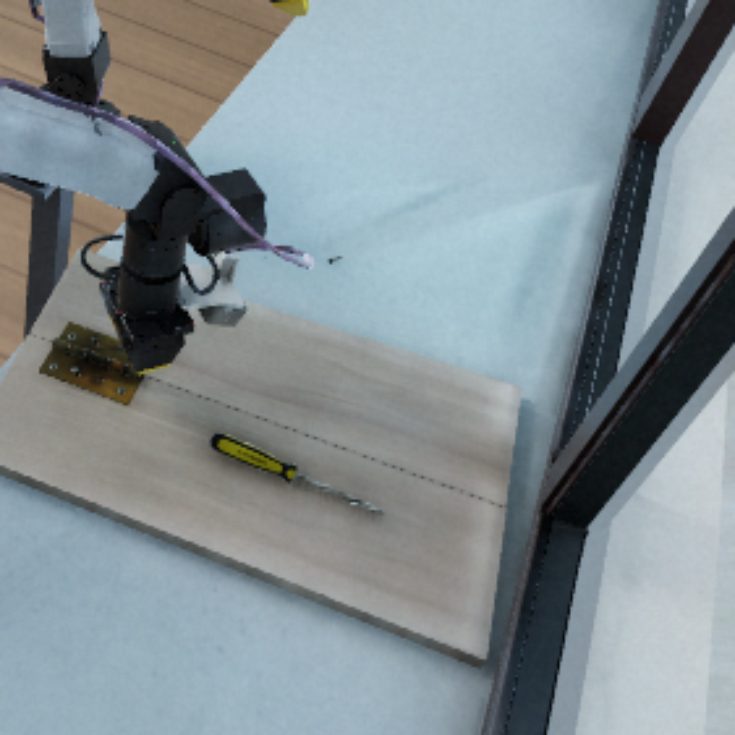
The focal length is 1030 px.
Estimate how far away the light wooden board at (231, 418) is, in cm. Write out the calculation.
Physical size ≈ 52.0 cm
Edges: (26, 336), (504, 529)
Apparent size = √((504 - 26)² + (529 - 336)²) = 515 px
Distance = focal length · physical size / apparent size = 1030 · 52.0 / 515 = 104.0 cm
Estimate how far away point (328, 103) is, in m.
1.533
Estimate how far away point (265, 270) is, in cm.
124.4
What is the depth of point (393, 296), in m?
1.249
